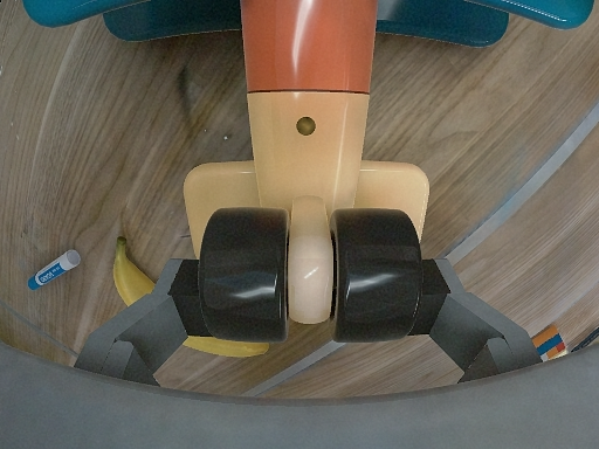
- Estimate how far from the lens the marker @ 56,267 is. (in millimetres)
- 250 mm
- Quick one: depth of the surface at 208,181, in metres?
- 0.13 m
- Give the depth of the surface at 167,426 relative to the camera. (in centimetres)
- 4 cm
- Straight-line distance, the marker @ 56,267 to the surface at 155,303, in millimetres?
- 286 mm
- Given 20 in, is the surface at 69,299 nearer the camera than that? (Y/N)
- Y
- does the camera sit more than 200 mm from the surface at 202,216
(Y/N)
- N
